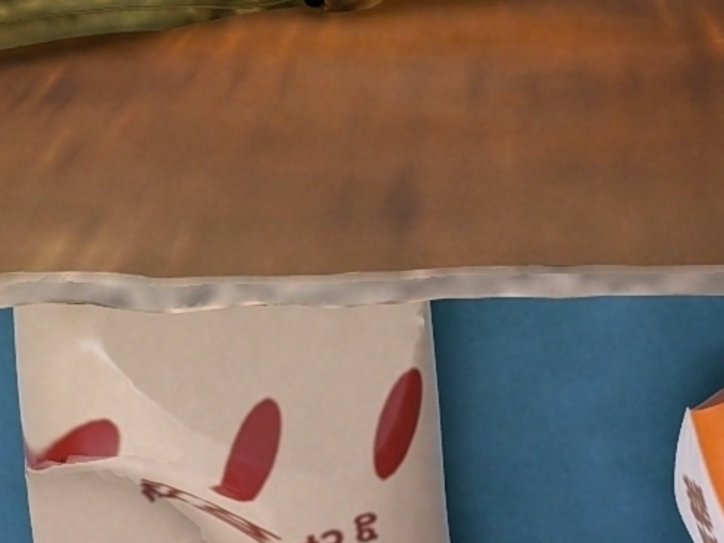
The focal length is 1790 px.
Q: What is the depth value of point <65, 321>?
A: 0.304 m
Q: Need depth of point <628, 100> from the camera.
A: 0.234 m
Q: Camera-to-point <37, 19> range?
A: 0.268 m
